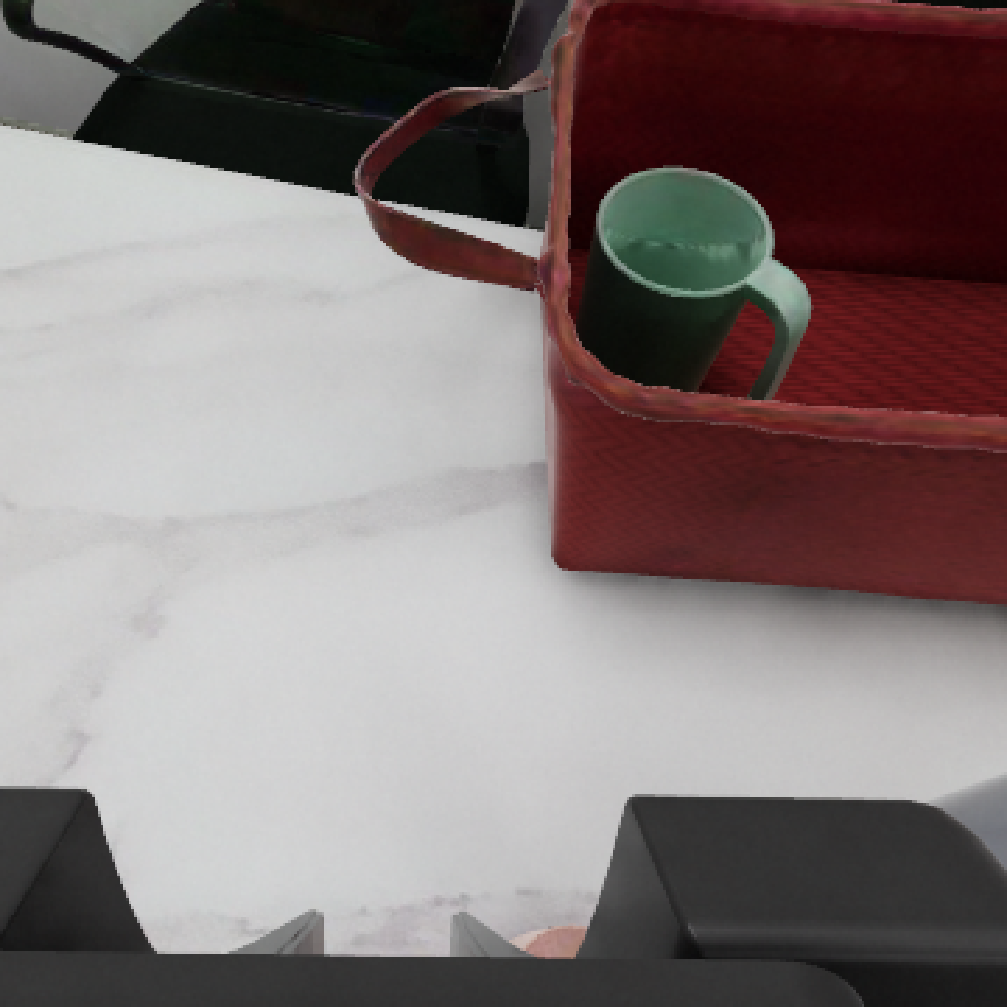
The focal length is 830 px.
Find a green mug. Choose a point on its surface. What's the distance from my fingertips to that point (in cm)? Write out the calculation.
Where the fingertips would meet: pixel (388, 932), depth ~ 14.7 cm
Green mug: pixel (653, 292), depth ~ 39.0 cm
Ahead = object depth - fingertip depth = 39.0 - 14.7 = 24.3 cm
Right of the fingertips ~ 11.4 cm
Down from the fingertips ~ -17.5 cm
Total distance = sqrt(ahead**2 + right**2 + down**2) = sqrt(24.3**2 + 11.4**2 + (-17.5)**2) = 32.0 cm
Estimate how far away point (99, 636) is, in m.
0.432
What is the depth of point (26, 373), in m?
0.513
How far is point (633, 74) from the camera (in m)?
0.458
